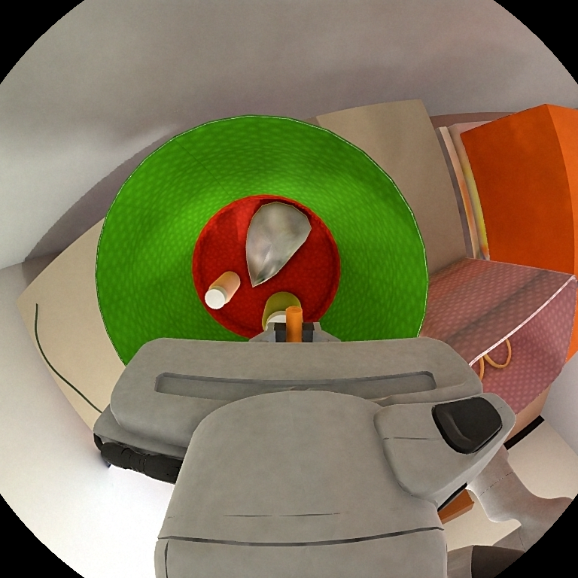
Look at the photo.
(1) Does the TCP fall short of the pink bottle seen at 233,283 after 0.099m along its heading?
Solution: yes
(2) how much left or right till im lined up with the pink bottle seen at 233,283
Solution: To be in line with the pink bottle seen at 233,283, the fingertips should slide 0.085m to the left.
